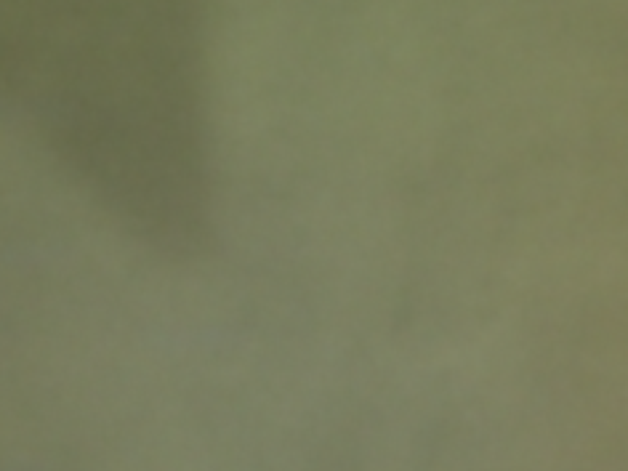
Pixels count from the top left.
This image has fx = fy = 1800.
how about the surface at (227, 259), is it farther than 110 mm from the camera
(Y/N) Y
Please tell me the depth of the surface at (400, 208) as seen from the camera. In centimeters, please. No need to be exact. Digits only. 25
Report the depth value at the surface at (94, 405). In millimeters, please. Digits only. 247
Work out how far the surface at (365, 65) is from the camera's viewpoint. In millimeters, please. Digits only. 248
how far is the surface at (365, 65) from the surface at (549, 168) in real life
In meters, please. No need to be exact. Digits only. 0.03
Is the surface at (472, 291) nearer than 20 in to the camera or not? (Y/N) Y
